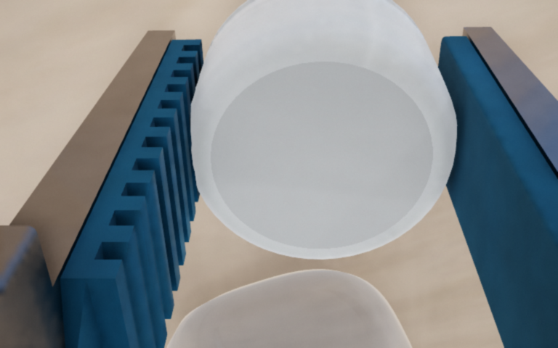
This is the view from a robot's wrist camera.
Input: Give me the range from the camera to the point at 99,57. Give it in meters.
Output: 0.133 meters
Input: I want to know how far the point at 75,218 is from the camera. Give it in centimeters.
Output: 4.9 centimeters
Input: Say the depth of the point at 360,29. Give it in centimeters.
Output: 6.8 centimeters
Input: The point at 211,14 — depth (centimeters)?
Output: 12.7 centimeters
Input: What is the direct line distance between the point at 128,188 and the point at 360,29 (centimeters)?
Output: 3.1 centimeters
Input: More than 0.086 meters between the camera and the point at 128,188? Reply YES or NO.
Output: NO
